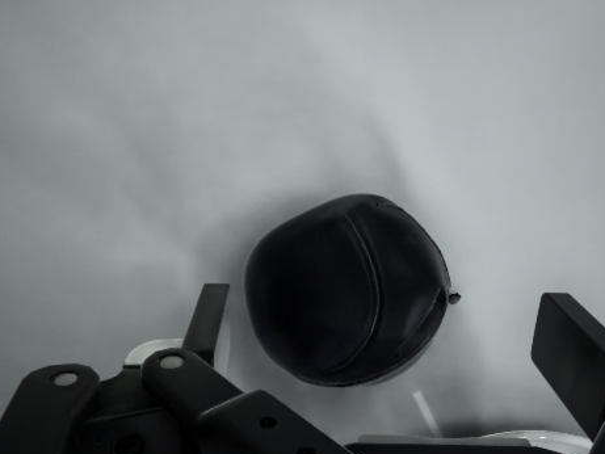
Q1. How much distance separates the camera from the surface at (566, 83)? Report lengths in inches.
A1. 6.8 inches.

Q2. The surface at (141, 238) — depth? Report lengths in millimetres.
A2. 183 millimetres.

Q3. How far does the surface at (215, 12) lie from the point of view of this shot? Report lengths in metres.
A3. 0.162 metres.

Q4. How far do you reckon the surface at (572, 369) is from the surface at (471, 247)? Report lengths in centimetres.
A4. 5.9 centimetres.

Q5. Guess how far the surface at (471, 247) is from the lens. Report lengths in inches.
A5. 7.5 inches.

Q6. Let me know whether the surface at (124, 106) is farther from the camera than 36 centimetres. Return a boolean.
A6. False

